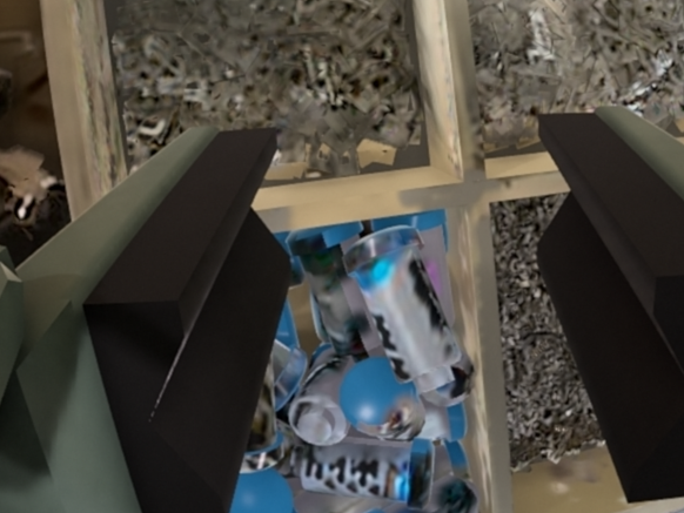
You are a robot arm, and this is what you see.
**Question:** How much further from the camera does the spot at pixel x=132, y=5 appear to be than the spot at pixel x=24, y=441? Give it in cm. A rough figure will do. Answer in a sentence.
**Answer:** Seen from the camera, the spot at pixel x=132, y=5 lies further off than the spot at pixel x=24, y=441 by about 12 centimetres.

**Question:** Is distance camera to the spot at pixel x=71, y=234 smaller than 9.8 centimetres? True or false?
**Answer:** True.

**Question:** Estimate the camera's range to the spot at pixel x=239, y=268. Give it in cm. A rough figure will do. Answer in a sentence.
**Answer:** In this image, the depth of the spot at pixel x=239, y=268 is roughly 9 centimetres.

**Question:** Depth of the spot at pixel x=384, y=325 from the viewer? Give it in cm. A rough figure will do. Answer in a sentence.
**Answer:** Measured from the camera, the spot at pixel x=384, y=325 is 15 centimetres away.

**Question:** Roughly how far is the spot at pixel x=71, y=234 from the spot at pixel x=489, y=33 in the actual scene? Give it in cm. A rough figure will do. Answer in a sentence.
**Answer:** As the crow flies, the spot at pixel x=71, y=234 to the spot at pixel x=489, y=33 is 14 centimetres.

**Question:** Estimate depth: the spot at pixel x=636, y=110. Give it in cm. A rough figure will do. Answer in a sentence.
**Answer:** In camera coordinates, the spot at pixel x=636, y=110 has a depth of 19 centimetres.

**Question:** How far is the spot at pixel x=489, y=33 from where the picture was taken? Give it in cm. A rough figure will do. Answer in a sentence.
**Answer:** The camera is separated from the spot at pixel x=489, y=33 by 18 centimetres.

